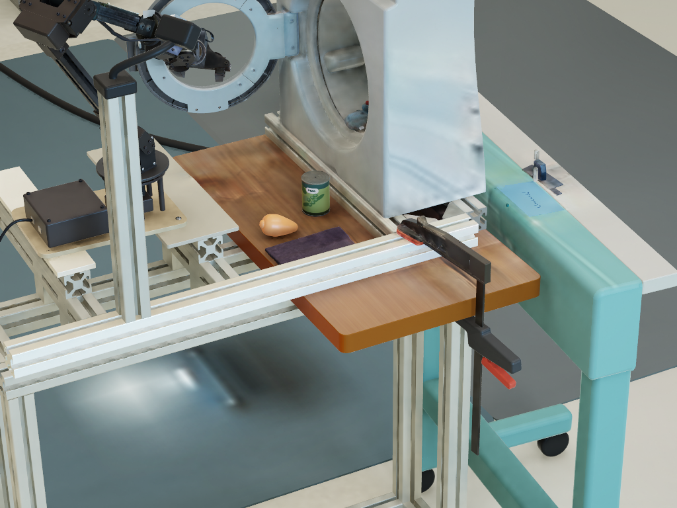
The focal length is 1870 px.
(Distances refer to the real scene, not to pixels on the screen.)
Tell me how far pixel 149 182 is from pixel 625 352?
0.710 meters

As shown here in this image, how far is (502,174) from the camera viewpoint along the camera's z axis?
2854mm

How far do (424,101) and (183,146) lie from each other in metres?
1.968

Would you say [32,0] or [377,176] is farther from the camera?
[377,176]

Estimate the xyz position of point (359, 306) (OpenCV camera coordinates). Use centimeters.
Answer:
(2.9, 7.4, 262.5)

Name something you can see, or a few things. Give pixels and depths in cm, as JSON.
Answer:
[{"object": "green can", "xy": [310, 205], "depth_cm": 283.6}, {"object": "washing machine", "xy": [429, 92], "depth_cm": 268.7}]

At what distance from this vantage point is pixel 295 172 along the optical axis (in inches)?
116.73

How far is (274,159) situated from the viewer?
3.006m

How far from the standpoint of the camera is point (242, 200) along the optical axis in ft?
9.480

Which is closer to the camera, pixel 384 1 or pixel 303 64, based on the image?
pixel 384 1

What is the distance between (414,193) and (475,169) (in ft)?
0.340

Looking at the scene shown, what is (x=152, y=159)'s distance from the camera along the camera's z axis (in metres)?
2.622

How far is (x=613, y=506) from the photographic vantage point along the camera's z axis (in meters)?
2.787

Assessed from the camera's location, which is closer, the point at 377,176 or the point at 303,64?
the point at 377,176

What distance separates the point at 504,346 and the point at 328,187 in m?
0.401

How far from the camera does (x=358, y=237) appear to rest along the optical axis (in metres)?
2.791

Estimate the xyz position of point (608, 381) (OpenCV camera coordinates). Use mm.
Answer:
(384, 181, 2659)

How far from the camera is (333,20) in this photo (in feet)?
9.525
